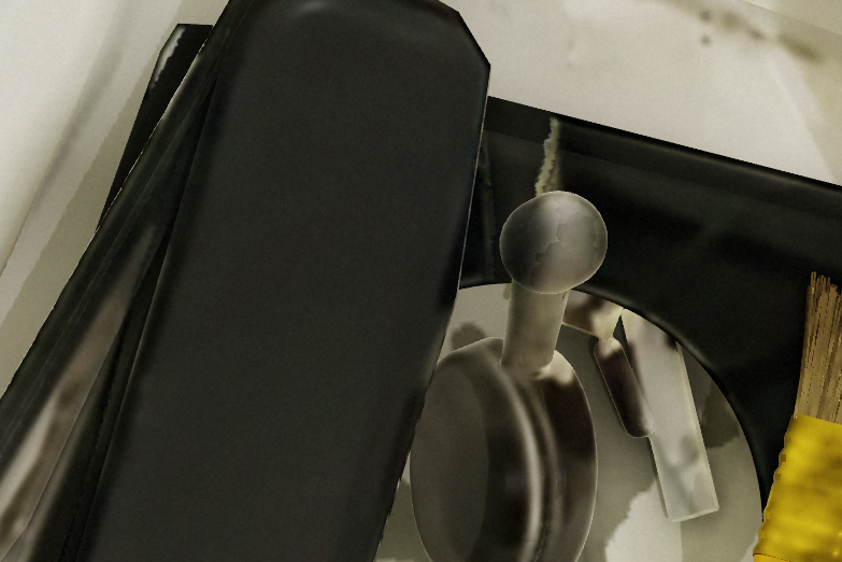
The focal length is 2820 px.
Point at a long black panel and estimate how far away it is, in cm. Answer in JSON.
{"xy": [257, 327], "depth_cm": 64.4}
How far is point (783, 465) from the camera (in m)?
0.628
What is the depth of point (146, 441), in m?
0.638
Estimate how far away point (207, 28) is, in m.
0.692
